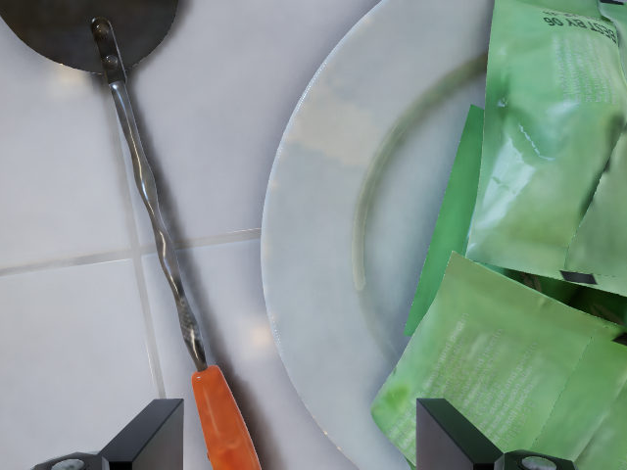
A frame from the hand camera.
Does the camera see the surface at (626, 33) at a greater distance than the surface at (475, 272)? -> Yes.
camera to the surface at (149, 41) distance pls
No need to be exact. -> 18 centimeters.
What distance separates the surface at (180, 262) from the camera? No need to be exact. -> 19 centimeters.
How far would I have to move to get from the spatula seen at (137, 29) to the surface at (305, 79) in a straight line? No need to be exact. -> 6 centimeters.
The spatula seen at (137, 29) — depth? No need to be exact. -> 18 centimeters.
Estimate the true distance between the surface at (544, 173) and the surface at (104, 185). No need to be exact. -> 15 centimeters.
